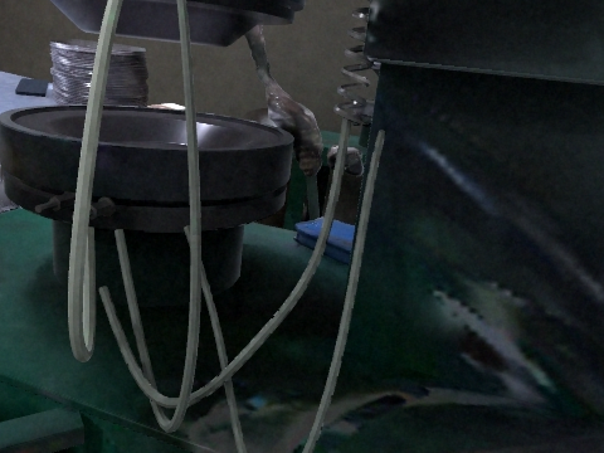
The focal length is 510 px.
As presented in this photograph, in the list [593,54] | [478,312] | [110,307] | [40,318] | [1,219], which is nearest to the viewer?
[593,54]

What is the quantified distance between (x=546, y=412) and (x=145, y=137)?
0.407 meters

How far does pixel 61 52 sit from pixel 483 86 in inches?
44.53

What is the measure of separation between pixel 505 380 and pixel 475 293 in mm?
63

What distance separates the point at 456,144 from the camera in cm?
31.6

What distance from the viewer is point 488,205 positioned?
1.048 feet

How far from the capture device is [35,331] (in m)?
0.347

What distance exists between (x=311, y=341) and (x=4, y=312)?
22.7 centimetres

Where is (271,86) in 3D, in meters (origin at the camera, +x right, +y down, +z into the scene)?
(-0.071, -0.321, 1.172)

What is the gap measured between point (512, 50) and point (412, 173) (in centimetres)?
9.4

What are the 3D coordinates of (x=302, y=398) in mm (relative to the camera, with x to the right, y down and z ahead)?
(0, 106, 316)

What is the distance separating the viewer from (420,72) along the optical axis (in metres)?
0.311

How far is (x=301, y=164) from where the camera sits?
1.219m

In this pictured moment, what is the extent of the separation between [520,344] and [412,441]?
100 mm

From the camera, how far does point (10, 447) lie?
0.257 m

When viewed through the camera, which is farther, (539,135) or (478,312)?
(478,312)

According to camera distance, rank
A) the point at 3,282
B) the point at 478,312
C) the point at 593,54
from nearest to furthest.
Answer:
the point at 593,54 → the point at 478,312 → the point at 3,282

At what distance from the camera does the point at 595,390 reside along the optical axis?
330 millimetres

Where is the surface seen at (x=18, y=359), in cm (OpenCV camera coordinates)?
(-18.0, 8.4, 31.5)

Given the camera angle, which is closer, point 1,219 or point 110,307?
point 110,307

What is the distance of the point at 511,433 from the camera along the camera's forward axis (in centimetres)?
31.1

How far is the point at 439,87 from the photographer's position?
1.016 feet

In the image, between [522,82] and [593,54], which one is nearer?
[593,54]
